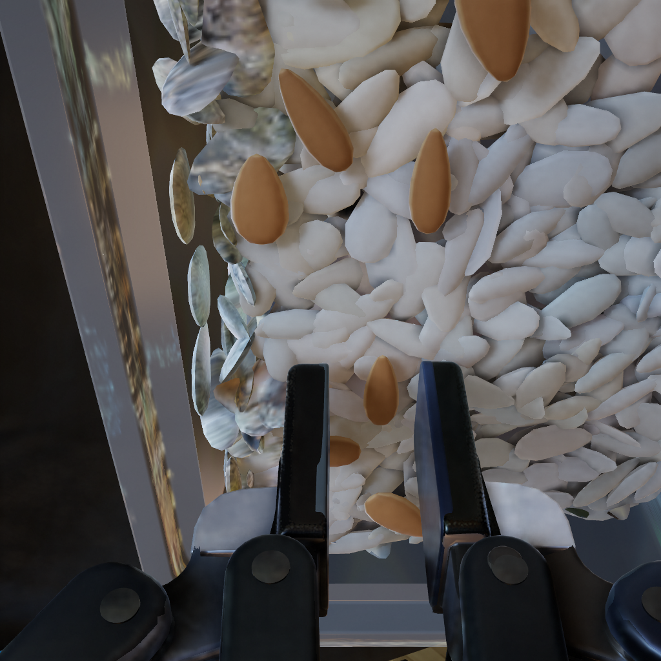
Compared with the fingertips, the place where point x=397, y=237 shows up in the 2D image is higher.
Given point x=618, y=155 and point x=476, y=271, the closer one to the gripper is point x=476, y=271.
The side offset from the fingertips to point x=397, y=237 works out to 0.3 centimetres to the right.
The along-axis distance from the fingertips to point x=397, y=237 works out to 0.5 centimetres.
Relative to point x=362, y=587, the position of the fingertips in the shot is higher.
